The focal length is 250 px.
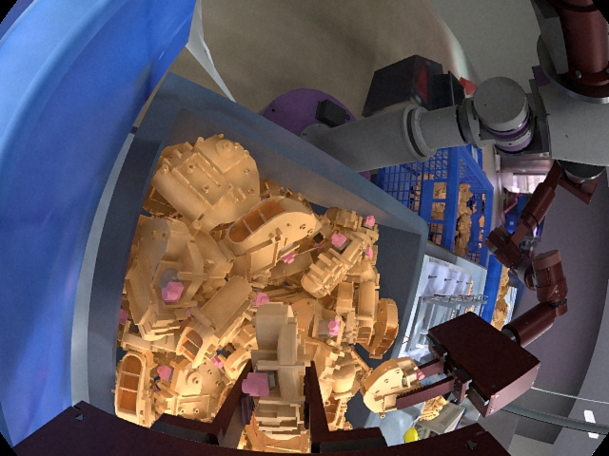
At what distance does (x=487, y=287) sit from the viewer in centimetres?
104.9

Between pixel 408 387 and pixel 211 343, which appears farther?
pixel 408 387

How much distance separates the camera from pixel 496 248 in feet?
1.868

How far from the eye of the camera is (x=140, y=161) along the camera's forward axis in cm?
14.0

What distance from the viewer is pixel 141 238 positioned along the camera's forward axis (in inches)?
5.96

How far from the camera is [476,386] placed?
196mm

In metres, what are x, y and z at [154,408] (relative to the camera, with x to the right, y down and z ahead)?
(-0.130, 0.157, 0.153)

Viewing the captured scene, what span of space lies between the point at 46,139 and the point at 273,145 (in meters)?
0.164

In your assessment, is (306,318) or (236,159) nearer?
(236,159)

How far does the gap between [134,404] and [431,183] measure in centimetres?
125.7

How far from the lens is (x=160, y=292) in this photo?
0.141m

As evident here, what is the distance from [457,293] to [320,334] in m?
0.597

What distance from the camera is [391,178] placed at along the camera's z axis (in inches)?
56.22

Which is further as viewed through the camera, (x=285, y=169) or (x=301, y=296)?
(x=301, y=296)

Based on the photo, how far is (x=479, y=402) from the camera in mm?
188

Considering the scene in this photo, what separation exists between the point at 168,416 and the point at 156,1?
0.203 meters

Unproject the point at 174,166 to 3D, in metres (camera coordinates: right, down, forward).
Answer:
(-0.093, -0.044, 0.160)
